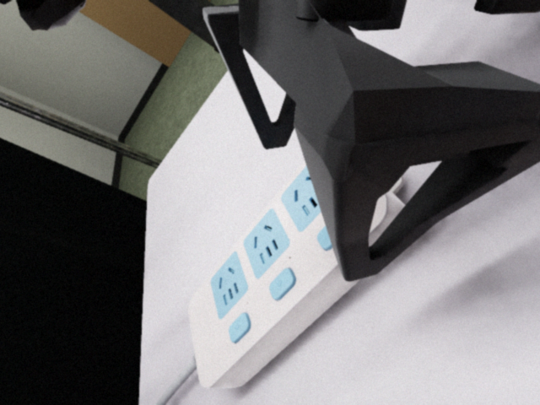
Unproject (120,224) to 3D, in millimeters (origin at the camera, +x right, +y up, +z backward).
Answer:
(-736, -109, -1575)

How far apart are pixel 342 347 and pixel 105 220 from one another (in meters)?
1.585

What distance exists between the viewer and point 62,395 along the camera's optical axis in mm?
1025

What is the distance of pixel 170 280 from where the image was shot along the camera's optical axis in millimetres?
347

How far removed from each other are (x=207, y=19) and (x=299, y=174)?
0.313 ft

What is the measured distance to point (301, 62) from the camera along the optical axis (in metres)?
0.066

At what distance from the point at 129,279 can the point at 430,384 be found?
1486mm

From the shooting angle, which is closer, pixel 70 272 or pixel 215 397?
pixel 215 397

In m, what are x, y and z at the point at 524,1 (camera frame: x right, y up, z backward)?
(0.057, 0.045, -0.072)

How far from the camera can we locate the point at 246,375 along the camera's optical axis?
0.662ft

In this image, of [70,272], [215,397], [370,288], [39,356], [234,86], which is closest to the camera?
[370,288]

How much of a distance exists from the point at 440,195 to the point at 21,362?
51.21 inches

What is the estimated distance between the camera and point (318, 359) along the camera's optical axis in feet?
0.588

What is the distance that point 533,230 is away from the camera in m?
0.126

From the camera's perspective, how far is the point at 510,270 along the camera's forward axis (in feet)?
0.418

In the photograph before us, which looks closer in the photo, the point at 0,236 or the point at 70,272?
the point at 0,236

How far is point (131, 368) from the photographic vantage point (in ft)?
4.000

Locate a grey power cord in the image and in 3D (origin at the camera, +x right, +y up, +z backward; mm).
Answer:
(187, 373), at (-62, -129, -242)
